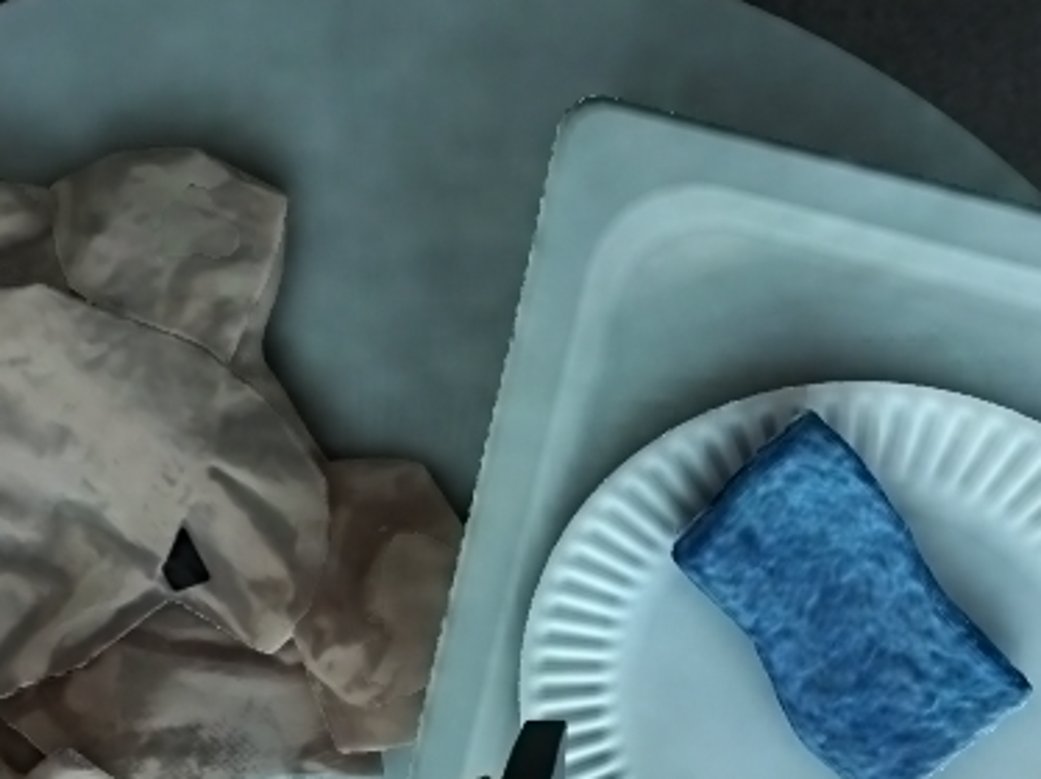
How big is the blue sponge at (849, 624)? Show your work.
Actual size ≈ 11.3 cm
Opposite edges: (735, 473), (951, 759)
Apparent size = √((951 - 735)² + (759 - 473)²) = 358 px
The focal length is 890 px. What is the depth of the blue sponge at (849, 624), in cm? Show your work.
Distance = focal length × actual size / apparent size = 890 × 11.3 / 358 = 28.1 cm
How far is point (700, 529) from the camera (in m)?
0.268
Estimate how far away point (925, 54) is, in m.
1.097
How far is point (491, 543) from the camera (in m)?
0.290
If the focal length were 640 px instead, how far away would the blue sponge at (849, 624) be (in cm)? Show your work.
Distance = focal length × actual size / apparent size = 640 × 11.3 / 358 = 20.2 cm
